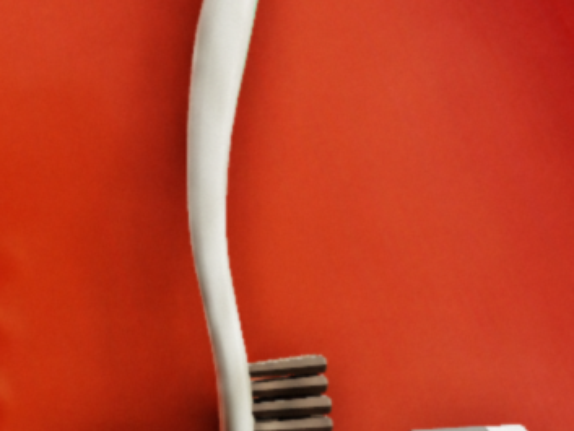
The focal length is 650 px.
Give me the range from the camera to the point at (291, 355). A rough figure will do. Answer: 10 cm
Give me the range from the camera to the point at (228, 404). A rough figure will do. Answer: 9 cm
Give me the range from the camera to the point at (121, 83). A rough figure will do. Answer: 11 cm
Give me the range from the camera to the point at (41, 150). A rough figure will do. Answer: 10 cm
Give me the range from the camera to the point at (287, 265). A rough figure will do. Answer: 10 cm
